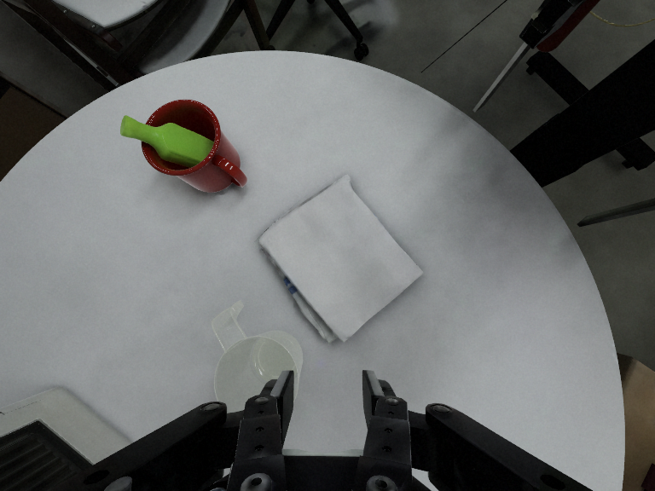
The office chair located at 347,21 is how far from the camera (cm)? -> 112.3
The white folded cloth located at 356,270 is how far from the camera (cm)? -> 32.7
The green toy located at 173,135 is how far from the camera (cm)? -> 30.0
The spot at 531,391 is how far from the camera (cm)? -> 31.4
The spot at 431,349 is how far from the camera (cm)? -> 32.7
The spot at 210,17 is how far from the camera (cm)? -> 82.0
